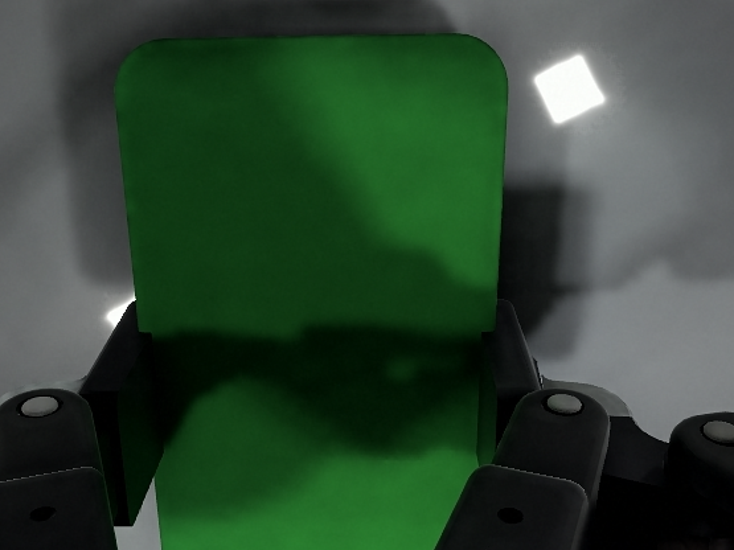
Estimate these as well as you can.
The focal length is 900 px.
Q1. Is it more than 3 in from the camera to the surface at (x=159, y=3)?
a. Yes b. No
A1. a

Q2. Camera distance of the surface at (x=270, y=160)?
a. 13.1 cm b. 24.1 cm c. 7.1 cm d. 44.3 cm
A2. a

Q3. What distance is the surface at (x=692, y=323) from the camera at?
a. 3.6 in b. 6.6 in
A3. b

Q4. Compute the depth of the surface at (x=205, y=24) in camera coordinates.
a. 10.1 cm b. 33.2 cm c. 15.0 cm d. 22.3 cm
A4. c

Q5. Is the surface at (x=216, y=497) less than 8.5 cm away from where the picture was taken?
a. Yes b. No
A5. b

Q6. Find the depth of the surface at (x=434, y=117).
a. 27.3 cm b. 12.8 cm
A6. b

